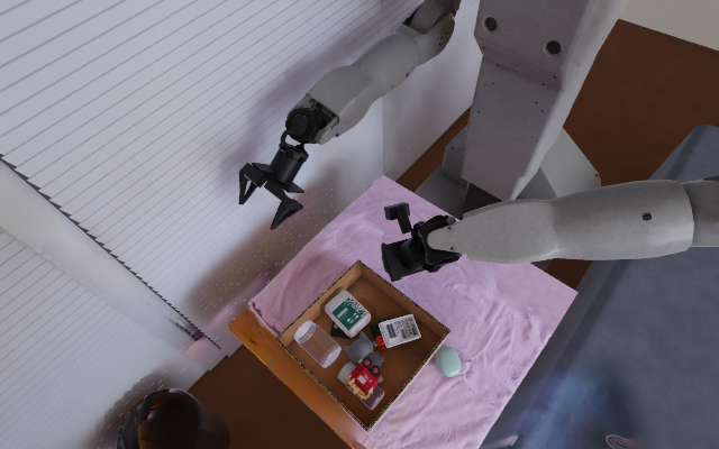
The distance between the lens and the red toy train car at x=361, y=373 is 0.781 metres.
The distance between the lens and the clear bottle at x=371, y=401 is 0.780 metres.
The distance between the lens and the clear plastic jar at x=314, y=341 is 0.834 metres.
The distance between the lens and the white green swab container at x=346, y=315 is 0.862 metres.
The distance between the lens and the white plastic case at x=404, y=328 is 0.862 metres.
